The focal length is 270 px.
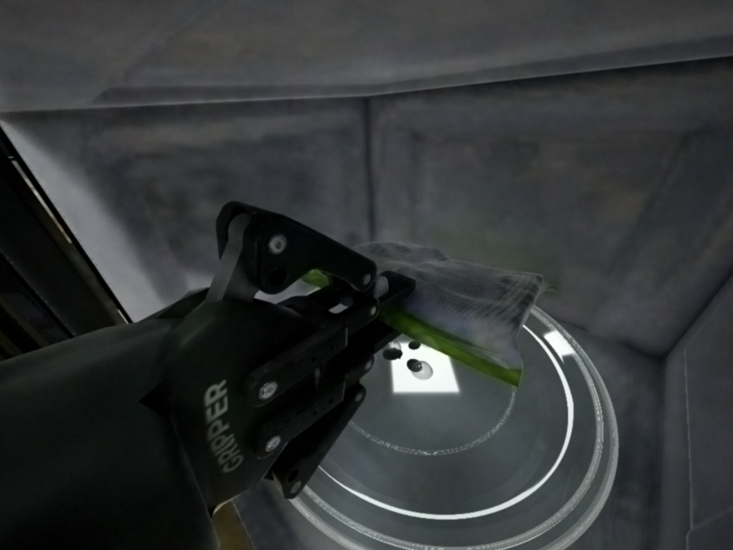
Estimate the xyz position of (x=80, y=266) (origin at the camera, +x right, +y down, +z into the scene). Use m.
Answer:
(-0.182, -0.005, 0.168)

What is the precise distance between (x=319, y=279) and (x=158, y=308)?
0.409 ft

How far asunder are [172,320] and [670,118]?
26.5cm

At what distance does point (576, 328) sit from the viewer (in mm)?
223

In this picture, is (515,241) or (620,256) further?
(515,241)

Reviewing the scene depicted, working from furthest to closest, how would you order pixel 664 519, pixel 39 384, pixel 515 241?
pixel 515 241, pixel 664 519, pixel 39 384

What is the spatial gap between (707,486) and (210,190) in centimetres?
30.3

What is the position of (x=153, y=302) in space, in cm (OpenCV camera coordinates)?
(-15.5, 2.0, 19.3)

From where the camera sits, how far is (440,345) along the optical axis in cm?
13.2

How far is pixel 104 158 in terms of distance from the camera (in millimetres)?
156

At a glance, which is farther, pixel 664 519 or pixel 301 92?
pixel 301 92

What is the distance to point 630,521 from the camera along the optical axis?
12.2cm

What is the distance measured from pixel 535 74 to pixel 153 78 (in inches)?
7.80

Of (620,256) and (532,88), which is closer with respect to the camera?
(532,88)

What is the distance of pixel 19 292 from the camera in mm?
149

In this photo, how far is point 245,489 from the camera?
100 mm

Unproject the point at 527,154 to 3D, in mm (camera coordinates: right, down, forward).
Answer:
(130, -97, 220)

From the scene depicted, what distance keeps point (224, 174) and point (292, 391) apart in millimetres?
186

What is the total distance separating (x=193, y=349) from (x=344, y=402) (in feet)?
0.297

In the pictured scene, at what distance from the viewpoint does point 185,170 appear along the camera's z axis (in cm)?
19.3

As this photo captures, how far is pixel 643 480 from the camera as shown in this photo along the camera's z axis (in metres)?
0.135

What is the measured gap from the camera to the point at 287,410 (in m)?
0.101

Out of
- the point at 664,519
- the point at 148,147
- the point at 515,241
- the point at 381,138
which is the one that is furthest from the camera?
the point at 381,138
